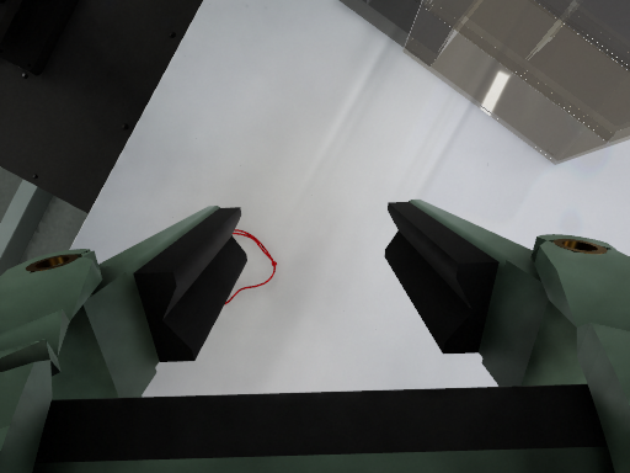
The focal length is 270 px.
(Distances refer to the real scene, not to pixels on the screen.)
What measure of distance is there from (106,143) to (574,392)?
641mm

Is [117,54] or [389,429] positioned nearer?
[389,429]

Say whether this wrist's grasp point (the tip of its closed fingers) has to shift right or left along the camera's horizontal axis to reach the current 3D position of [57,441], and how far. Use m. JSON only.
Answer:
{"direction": "left", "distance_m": 0.020}

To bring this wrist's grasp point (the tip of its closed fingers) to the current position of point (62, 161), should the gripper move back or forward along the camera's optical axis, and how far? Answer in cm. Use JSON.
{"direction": "forward", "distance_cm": 38.8}

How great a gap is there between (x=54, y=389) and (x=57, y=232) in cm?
116.2

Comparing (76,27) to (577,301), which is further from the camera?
(76,27)

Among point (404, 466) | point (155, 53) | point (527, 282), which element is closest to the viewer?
point (404, 466)

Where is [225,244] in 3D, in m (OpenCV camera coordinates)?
(-0.031, 0.003, 0.092)

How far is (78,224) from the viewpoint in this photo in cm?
87.7

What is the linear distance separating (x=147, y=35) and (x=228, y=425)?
0.674 metres

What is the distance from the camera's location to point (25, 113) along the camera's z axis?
49.6 cm

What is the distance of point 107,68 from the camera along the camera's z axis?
49.1 centimetres

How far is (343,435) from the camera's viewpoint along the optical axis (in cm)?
2.1

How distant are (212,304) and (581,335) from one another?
0.224 ft

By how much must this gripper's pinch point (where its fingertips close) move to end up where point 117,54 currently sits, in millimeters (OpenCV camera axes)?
(-362, -330, 387)

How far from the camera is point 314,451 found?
20 millimetres

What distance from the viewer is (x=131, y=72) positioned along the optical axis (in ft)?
1.603

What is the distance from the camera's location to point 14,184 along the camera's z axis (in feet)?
2.925

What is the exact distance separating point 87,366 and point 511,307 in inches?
2.76

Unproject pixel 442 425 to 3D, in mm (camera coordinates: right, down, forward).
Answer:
(10, 15, 21)

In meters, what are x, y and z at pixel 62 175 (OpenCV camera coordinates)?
(-0.463, -0.111, 0.490)

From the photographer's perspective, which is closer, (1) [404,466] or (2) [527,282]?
(1) [404,466]

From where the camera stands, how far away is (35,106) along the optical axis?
49.6 centimetres

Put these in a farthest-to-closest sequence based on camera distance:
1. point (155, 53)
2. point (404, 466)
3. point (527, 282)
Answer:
point (155, 53), point (527, 282), point (404, 466)

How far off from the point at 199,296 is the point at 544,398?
0.214 feet

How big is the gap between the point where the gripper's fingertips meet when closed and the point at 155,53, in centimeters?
58.3

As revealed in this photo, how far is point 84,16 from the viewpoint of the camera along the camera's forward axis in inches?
19.50
